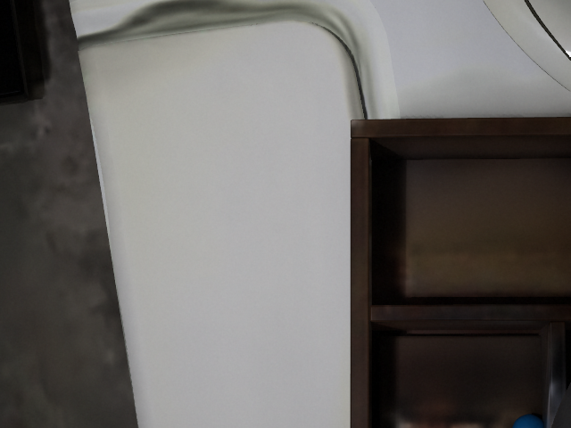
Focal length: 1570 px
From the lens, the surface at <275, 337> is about 0.66 metres away.
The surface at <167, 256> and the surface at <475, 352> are 0.16 metres apart.
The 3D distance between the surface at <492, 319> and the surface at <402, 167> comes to 0.08 metres.
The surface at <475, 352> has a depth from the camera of 0.60 metres.
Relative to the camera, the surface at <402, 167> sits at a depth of 0.62 metres.
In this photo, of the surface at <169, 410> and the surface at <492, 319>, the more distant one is the surface at <169, 410>.
